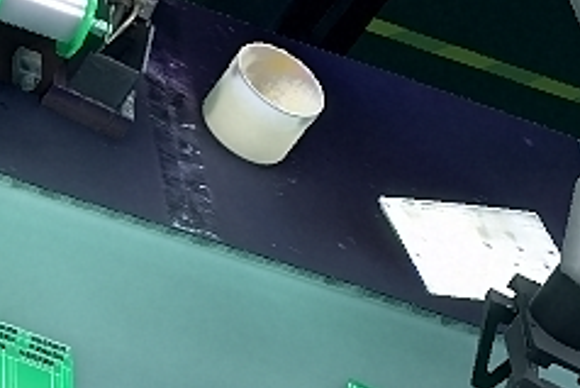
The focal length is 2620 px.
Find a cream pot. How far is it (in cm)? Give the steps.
Location: (283, 106)
Edge pixels: (224, 73), (299, 134)
Size in pixels = sqrt((299 - 224)^2 + (134 - 73)^2) = 97 px
Physical size ≈ 8.0 cm
Distance from the camera = focal length * physical size / size in pixels = 2620 * 8.0 / 97 = 216.1 cm
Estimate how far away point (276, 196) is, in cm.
215.3
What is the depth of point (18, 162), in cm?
200.9
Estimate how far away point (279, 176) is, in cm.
217.5
